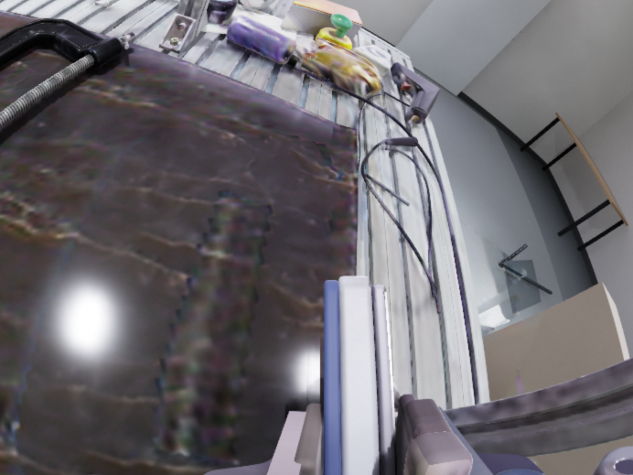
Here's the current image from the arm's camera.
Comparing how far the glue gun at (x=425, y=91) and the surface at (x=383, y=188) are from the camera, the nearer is the surface at (x=383, y=188).
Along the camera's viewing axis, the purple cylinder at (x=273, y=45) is 0.363 meters out.
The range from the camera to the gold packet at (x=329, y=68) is 0.385 meters.
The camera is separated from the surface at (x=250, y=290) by 0.224 meters.
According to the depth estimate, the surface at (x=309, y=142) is 0.334 meters from the camera.
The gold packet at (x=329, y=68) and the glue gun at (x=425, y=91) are 0.234 meters apart.
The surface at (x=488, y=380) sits 1.199 meters from the camera.
